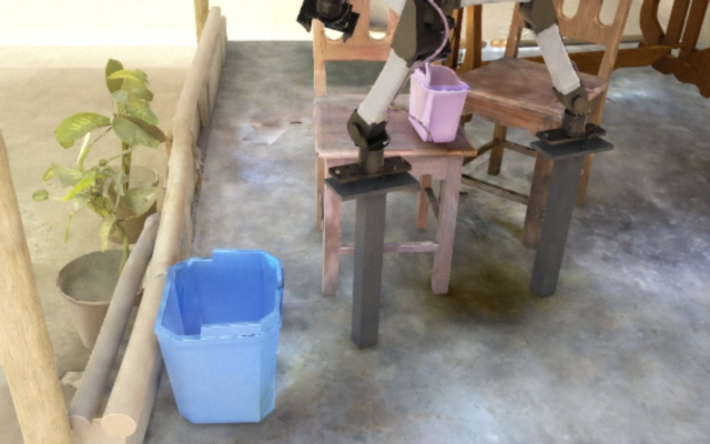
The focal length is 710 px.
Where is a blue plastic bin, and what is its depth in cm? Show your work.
Position in the image: (219, 306)
Endpoints: (214, 422), (221, 248)
Size in pixels = √((221 - 214)² + (422 - 248)²) = 174 px
Physical size ≈ 42.7 cm
Depth = focal length · physical size / size in pixels = 710 · 42.7 / 174 = 174.2 cm
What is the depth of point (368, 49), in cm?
219.4
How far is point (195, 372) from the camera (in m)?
1.61
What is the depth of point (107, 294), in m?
2.23
